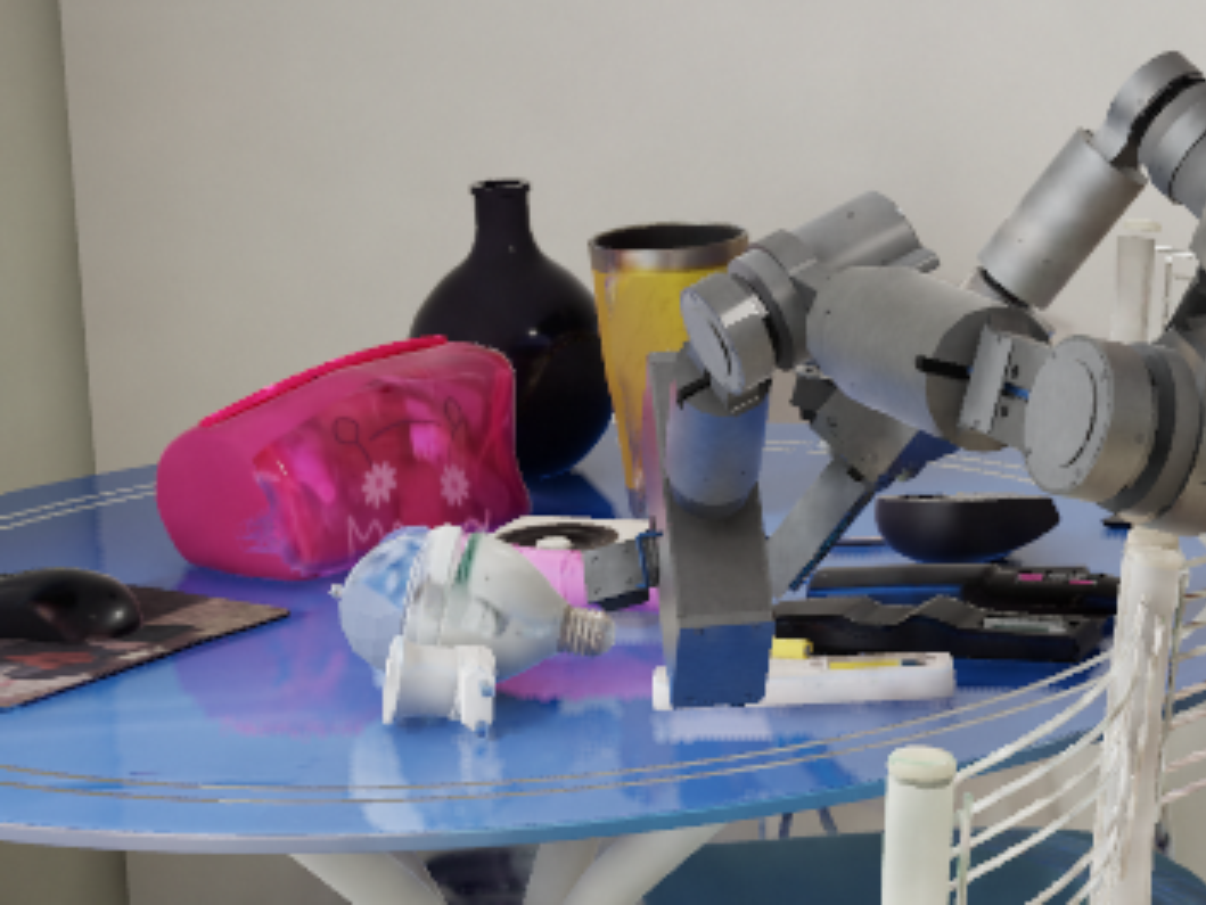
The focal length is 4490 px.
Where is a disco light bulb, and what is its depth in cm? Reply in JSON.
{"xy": [415, 595], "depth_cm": 218.9}
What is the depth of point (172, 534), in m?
2.516
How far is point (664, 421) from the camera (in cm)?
205.5
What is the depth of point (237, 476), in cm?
246.7
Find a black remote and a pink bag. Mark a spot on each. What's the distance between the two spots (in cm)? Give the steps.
Black remote: pixel (872, 623), depth ~ 226.3 cm
Pink bag: pixel (322, 428), depth ~ 248.3 cm
Offset across the image ~ 31.9 cm
Depth offset = 248.3 - 226.3 = 22.0 cm
Straight-line distance = sqrt(offset across the image**2 + depth offset**2) = sqrt(31.9**2 + 22.0**2) = 38.8 cm
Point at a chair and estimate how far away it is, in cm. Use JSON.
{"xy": [910, 770], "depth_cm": 171.8}
